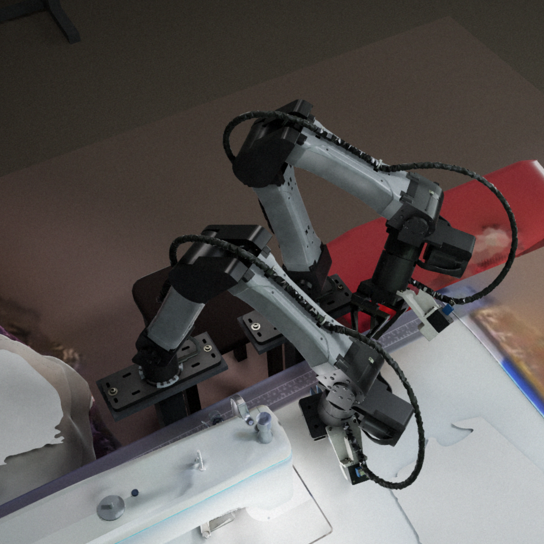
Find the distance between the spot at pixel (x=12, y=321) and the camera. A rough figure will do.
Answer:
~2.5 m
the spot at pixel (x=168, y=362) further from lens than the spot at pixel (x=199, y=521)
Answer:
yes
If I'm looking through this camera, how far away is the spot at pixel (x=435, y=136)? A rough figure will do.
Answer:
~3.0 m
How much farther from the viewer is the spot at pixel (x=252, y=317) than the spot at pixel (x=405, y=288)? A rough figure will do.
Answer:
~0.2 m
